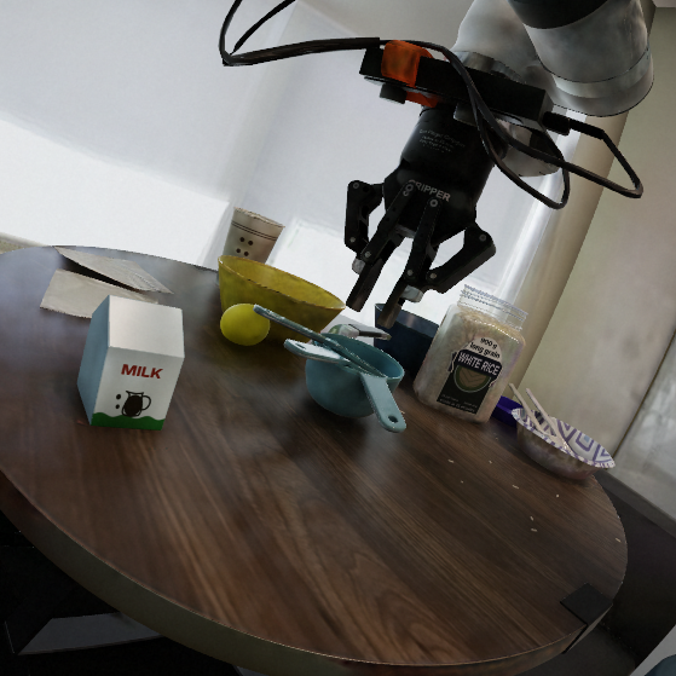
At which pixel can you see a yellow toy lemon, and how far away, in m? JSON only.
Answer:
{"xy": [241, 317], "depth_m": 0.507}

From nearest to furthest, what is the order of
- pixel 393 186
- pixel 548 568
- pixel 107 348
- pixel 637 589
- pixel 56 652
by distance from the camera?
pixel 107 348, pixel 548 568, pixel 393 186, pixel 56 652, pixel 637 589

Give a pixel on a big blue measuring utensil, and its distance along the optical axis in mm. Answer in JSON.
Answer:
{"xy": [325, 382], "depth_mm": 431}

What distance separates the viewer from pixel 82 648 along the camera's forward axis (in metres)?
0.490

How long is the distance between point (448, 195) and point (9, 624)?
69.0cm

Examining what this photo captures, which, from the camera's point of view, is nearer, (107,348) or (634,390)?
(107,348)

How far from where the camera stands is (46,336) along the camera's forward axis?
34.6 cm

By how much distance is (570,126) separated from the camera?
26.2cm

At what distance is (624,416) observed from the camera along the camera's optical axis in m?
1.811

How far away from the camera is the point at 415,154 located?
35.8 centimetres

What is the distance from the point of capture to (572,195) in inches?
75.19

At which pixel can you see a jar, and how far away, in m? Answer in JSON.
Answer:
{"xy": [486, 321], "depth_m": 0.567}

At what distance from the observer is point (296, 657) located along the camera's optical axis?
18.6cm

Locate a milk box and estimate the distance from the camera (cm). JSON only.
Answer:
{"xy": [115, 383], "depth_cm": 27.2}

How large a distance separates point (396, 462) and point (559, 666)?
49.04 inches

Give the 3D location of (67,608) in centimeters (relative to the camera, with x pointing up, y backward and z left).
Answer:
(-38.0, -53.6, 36.3)

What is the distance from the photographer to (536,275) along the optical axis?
198.0 cm

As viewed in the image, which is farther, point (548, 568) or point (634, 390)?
point (634, 390)

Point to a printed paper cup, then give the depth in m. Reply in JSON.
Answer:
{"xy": [258, 235], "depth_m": 0.717}

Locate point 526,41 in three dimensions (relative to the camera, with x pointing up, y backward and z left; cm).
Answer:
(23.9, -33.3, -15.8)

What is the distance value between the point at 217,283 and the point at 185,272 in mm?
53

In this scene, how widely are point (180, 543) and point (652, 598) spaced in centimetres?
163.7
